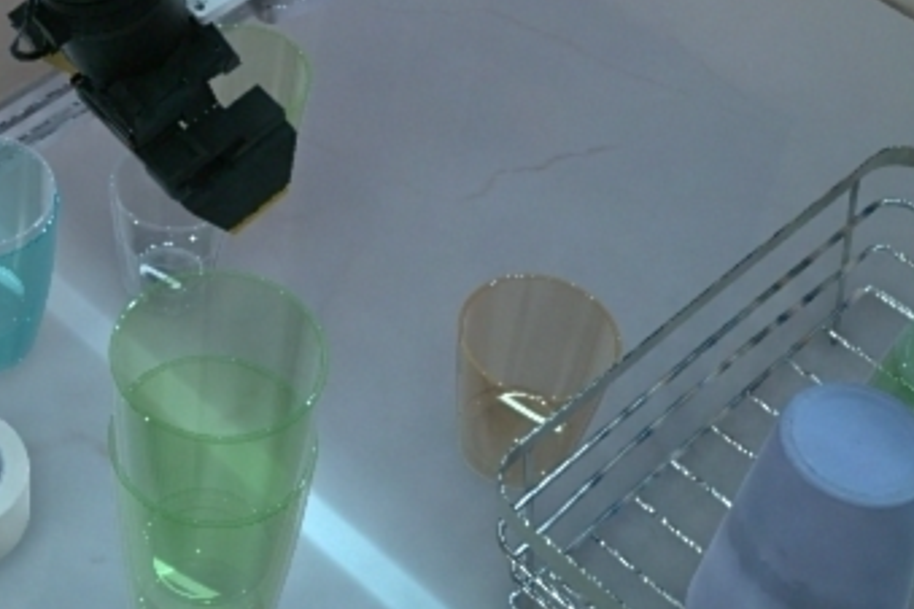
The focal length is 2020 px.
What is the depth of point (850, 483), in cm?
76.6
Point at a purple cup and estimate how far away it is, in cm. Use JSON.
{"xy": [769, 559], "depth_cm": 79.7}
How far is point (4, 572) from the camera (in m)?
0.910
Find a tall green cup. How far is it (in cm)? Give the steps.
Pixel: (192, 408)
Edges: (218, 270), (218, 519)
Size in pixels = 519 − 270 = 249 px
Physical size ≈ 9.5 cm
Distance from the camera = focal length × physical size / size in pixels = 2020 × 9.5 / 249 = 77.1 cm
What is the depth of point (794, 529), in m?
0.781
